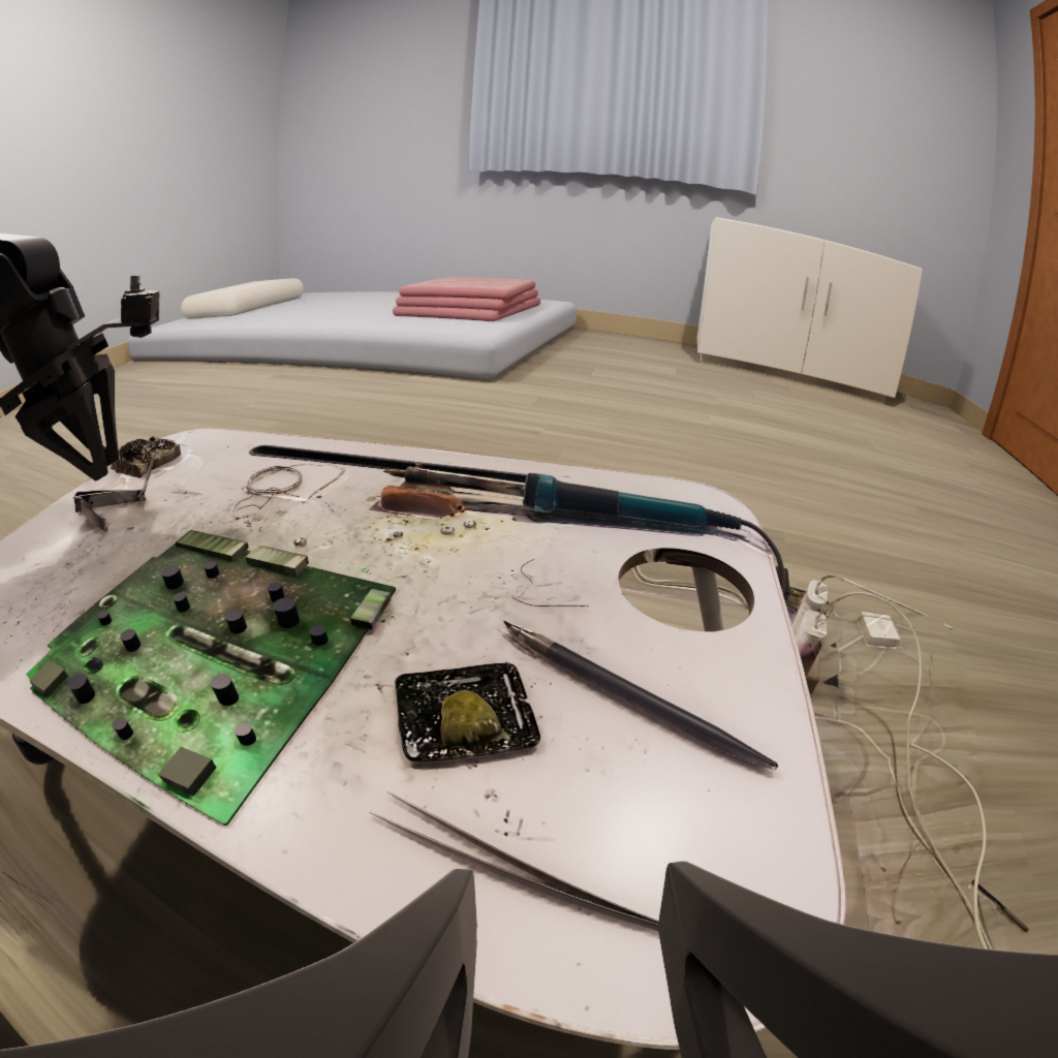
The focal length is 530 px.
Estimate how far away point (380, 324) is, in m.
1.679
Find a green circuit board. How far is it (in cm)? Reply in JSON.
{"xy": [179, 628], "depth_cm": 24.2}
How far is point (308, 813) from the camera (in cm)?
16.9
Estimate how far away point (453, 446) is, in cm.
111.9
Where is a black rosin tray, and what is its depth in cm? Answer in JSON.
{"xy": [453, 717], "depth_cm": 20.6}
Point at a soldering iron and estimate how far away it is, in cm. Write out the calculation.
Position in the image: (567, 498)
Opposite edges: (405, 470), (741, 526)
Apparent size = √((741 - 405)² + (526 - 470)²) = 341 px
True size ≈ 24.3 cm
Distance from the camera = focal length · true size / apparent size = 530 · 24.3 / 341 = 37.8 cm
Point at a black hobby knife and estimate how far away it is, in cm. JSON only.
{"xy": [609, 679], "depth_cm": 23.2}
